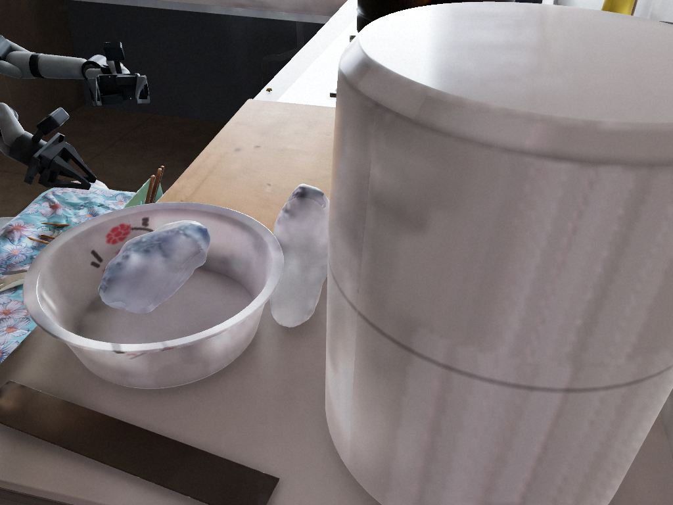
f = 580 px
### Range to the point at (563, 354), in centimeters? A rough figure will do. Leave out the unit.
28

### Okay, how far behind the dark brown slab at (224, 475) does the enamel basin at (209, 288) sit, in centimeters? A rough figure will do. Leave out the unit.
18

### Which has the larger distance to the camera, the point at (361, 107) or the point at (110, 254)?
point at (110, 254)

